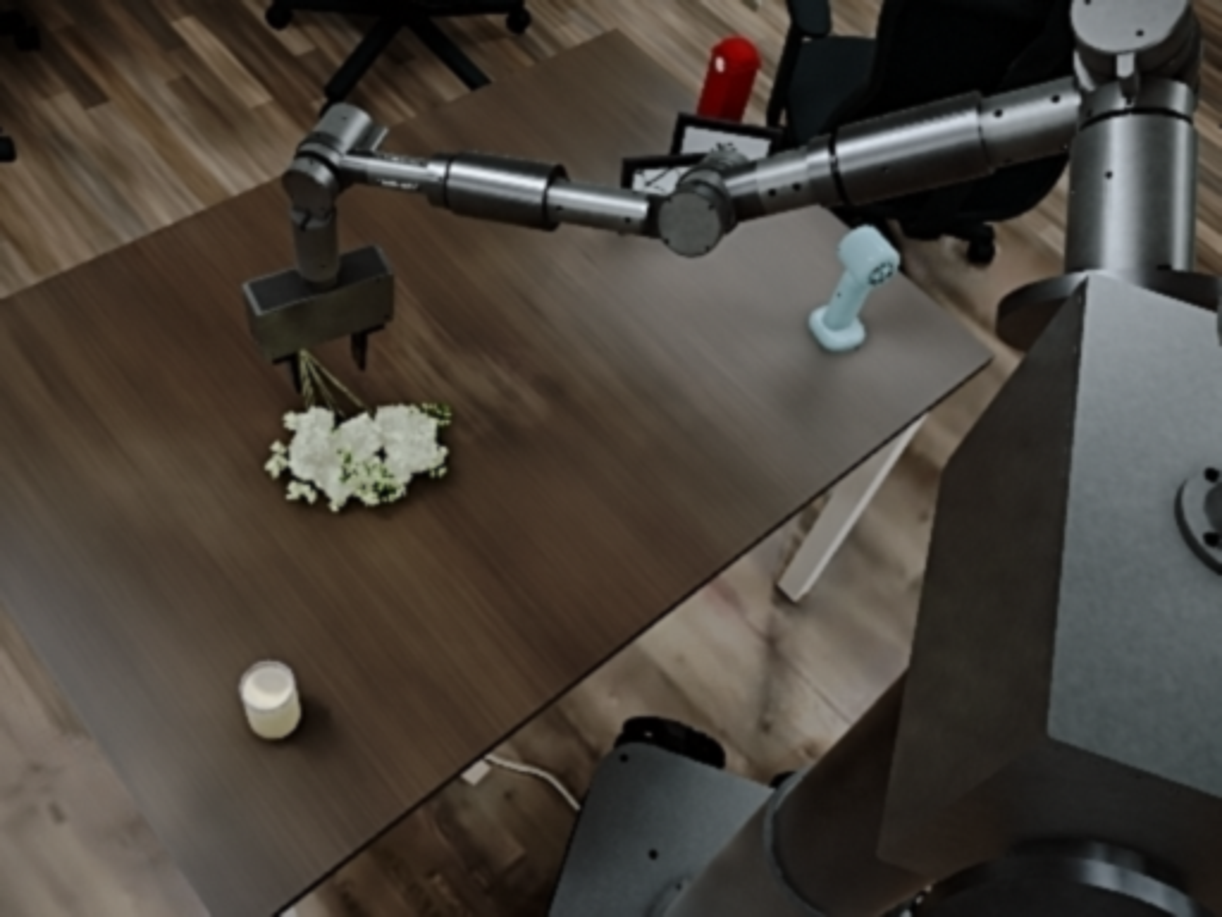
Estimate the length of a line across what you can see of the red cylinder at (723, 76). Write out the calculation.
True span ≈ 7.1 cm
Edges: (706, 72), (754, 84)
Span in the image = √((754 - 706)² + (84 - 72)²) = 49 px
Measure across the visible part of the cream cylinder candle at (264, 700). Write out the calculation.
True span ≈ 5.2 cm
Edges: (243, 705), (295, 694)
Span in the image = √((295 - 243)² + (705 - 694)²) = 53 px
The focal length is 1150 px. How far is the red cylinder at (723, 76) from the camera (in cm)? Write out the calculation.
Depth = focal length · true span / span in the image = 1150 · 7.1 / 49 = 166.6 cm
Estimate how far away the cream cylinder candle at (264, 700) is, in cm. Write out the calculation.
Depth = focal length · true span / span in the image = 1150 · 5.2 / 53 = 112.8 cm
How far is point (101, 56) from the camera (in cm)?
269.1
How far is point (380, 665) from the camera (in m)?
1.225
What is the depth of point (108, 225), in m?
2.426
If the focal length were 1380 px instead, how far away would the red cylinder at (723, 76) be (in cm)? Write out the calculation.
Depth = focal length · true span / span in the image = 1380 · 7.1 / 49 = 200.0 cm
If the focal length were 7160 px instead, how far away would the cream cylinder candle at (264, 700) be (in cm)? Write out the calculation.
Depth = focal length · true span / span in the image = 7160 · 5.2 / 53 = 702.5 cm
